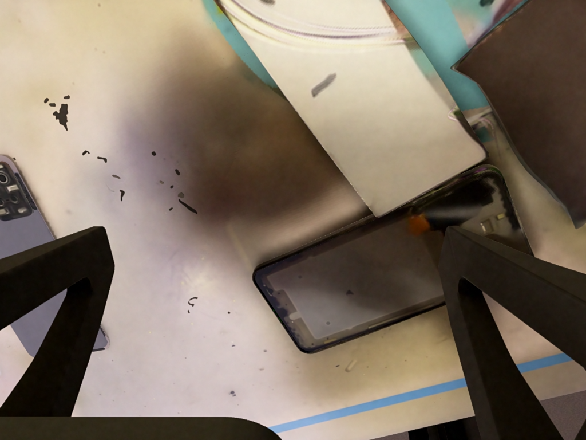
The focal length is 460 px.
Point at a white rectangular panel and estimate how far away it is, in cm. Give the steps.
Location: (342, 42)
Endpoints: (300, 116), (411, 33)
Size in the image = sqrt((411 - 300)^2 + (116 - 33)^2) = 139 px
Physical size ≈ 7.1 cm
Distance = focal length * physical size / size in the image = 460 * 7.1 / 139 = 23.5 cm
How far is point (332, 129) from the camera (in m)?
0.259
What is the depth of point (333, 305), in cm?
31.0
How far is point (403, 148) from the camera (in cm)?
25.8
